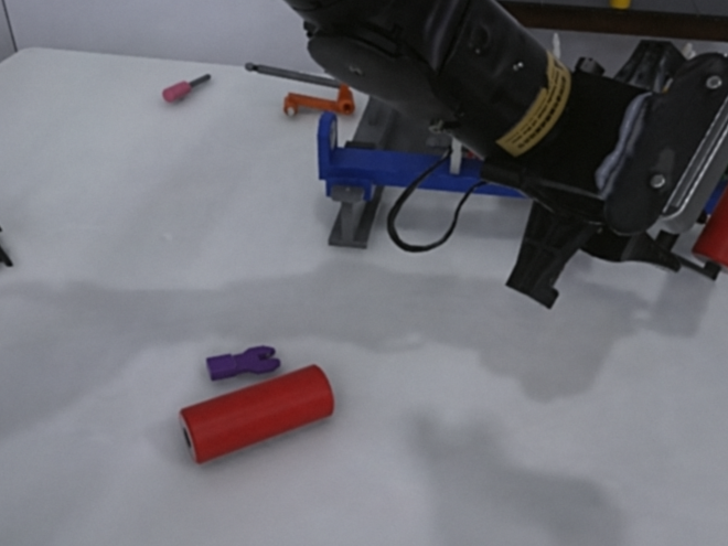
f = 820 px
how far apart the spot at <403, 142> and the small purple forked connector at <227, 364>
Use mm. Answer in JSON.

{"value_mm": 311}

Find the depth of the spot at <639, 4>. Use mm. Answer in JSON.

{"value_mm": 537}

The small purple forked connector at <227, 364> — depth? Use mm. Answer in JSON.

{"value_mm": 473}

